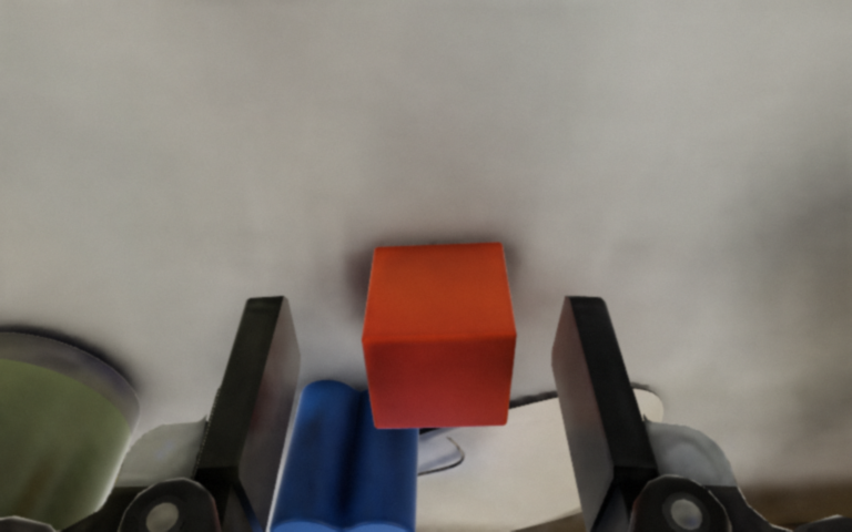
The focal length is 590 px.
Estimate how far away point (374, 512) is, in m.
0.139
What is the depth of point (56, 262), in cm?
13.7
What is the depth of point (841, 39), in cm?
10.1
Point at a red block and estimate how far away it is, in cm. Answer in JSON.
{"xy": [439, 377], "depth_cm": 11.6}
